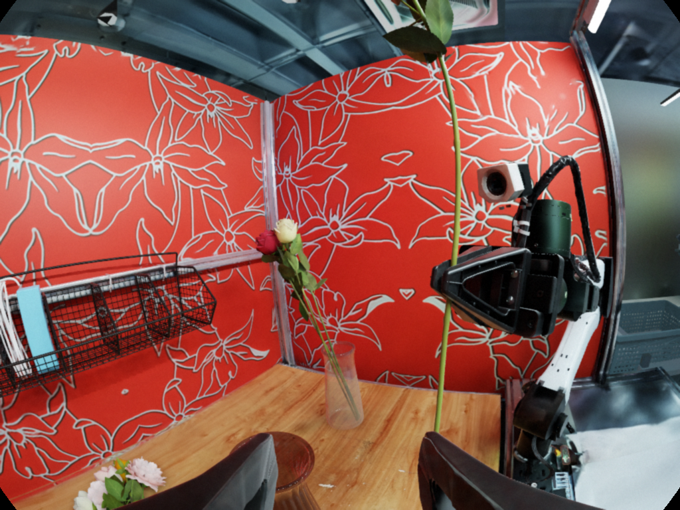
(1) What's the length of the vector from the light blue box at x=38, y=321 to the orange flower at x=121, y=465?
(A) 31.0 centimeters
(B) 168.1 centimeters
(C) 54.4 centimeters
(D) 95.6 centimeters
Solution: A
(2) What's the length of the vector from the cream rose at x=284, y=232 to the spot at x=136, y=64?
(A) 57.9 centimeters
(B) 113.7 centimeters
Solution: A
(3) What's the length of the vector from the spot at x=566, y=137 to the clear vase at x=343, y=401?
(A) 37.4 centimeters
(B) 81.2 centimeters
Solution: B
(4) What's the length of the vector from the black wire basket at x=146, y=275 to the spot at x=377, y=325?
(A) 227.0 centimeters
(B) 32.5 centimeters
(C) 118.7 centimeters
(D) 62.1 centimeters
Solution: D
(5) What's the length of the vector from the spot at x=283, y=288 to the spot at x=615, y=327?
(A) 152.5 centimeters
(B) 101.3 centimeters
Solution: B
(6) What's the length of the vector from the spot at x=453, y=324 to the spot at x=568, y=207?
(A) 7.1 centimeters
(B) 13.9 centimeters
(C) 53.1 centimeters
(D) 27.1 centimeters
Solution: C
(7) Which one is farther, camera-wise: the light blue box at x=38, y=321 or the spot at x=377, y=325?
(A) the light blue box at x=38, y=321
(B) the spot at x=377, y=325
Solution: B
(8) Could you estimate how far the cream rose at x=284, y=232 is from the camera?
(A) 34.8 centimeters
(B) 55.6 centimeters
(C) 89.0 centimeters
Solution: B
